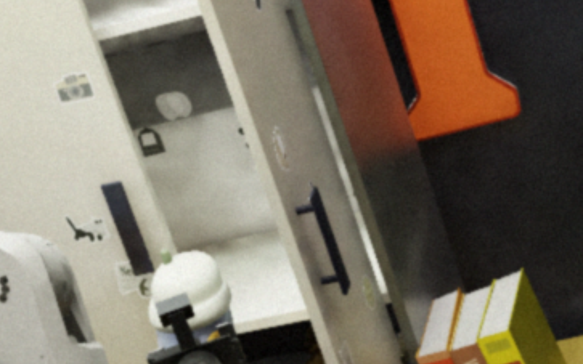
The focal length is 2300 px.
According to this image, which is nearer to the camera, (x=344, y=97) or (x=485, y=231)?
(x=344, y=97)

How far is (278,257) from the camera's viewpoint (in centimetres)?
326.0

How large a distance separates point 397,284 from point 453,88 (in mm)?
471

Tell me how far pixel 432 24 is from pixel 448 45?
39 millimetres

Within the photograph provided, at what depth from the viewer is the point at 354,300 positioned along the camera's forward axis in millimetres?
2908

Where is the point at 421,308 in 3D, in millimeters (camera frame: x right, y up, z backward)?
(175, -170, -3094)

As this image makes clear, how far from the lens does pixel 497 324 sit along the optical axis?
302.6 centimetres

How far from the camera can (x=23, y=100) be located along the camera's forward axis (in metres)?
2.989

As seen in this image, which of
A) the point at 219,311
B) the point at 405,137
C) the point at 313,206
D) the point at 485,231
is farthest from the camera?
the point at 485,231

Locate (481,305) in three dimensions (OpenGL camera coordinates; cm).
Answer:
(25.5, -16.7, -310.7)

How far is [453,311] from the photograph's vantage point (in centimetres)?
310.5

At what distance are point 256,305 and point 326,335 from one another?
36.6 cm

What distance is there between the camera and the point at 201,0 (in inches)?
103.10

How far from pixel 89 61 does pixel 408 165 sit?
0.503 meters

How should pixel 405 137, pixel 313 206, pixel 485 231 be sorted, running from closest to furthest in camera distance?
pixel 313 206
pixel 405 137
pixel 485 231

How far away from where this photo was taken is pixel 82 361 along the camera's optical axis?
2356mm

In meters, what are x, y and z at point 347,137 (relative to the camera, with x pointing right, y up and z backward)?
(0.071, 0.057, -2.926)

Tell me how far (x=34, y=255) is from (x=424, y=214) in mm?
964

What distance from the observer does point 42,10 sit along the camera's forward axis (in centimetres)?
292.8

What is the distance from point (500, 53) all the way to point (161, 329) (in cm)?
74.5

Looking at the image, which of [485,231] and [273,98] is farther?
[485,231]

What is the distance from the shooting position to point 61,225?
3059 millimetres

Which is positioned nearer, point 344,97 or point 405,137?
point 344,97
